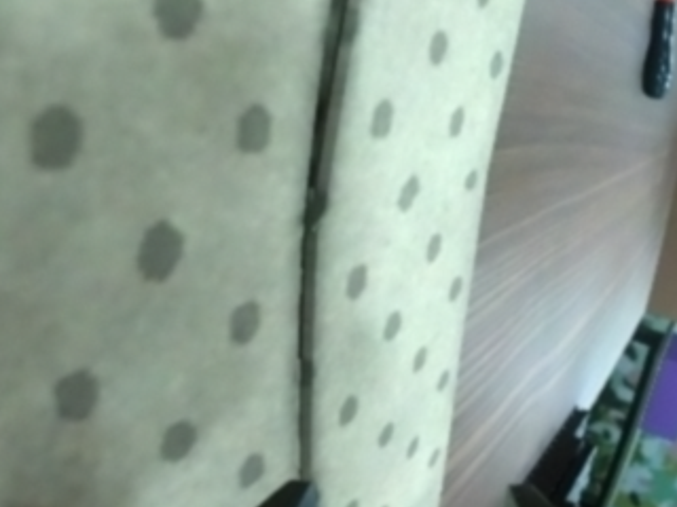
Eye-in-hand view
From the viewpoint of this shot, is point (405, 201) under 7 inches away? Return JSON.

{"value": true}

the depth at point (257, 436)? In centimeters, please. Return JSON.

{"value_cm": 11.7}

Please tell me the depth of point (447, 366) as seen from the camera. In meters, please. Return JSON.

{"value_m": 0.191}

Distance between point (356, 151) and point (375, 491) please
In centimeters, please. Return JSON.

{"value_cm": 10.8}

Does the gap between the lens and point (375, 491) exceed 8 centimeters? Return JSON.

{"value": true}

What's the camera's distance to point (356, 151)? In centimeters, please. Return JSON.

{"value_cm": 11.6}

